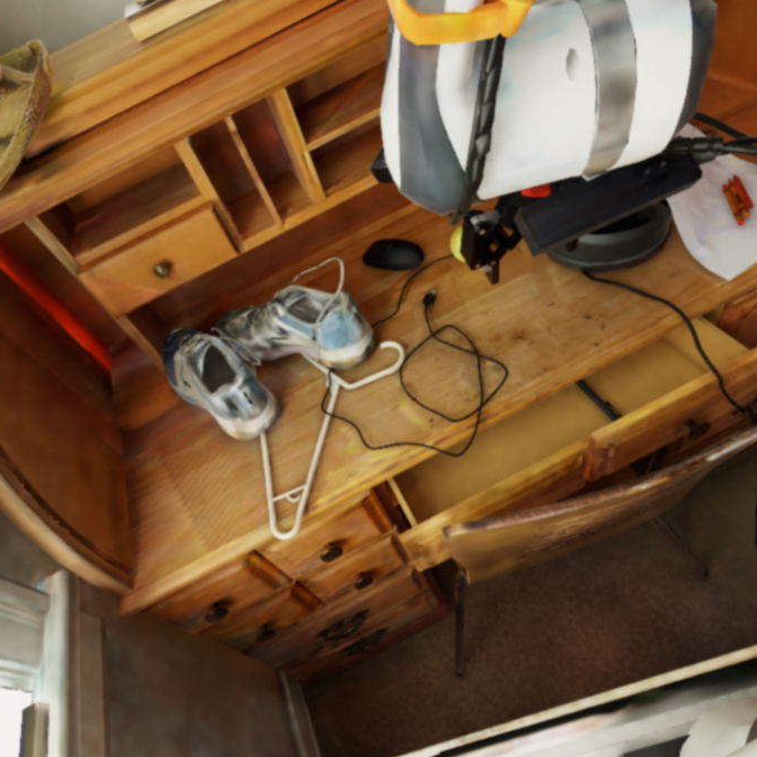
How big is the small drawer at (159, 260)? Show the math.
Real size ~ 20.6 cm
Edges: (94, 294), (226, 226)
Size in the image = sqrt((226 - 94)**2 + (294 - 226)**2) = 148 px
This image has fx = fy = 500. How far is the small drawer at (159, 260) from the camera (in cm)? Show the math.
Depth = focal length * real size / size in the image = 500 * 20.6 / 148 = 69.6 cm
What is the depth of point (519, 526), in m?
0.495
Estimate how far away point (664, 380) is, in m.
0.717
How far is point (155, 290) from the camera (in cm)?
72.3
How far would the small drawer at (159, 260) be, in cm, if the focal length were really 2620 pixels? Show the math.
Depth = focal length * real size / size in the image = 2620 * 20.6 / 148 = 364.7 cm
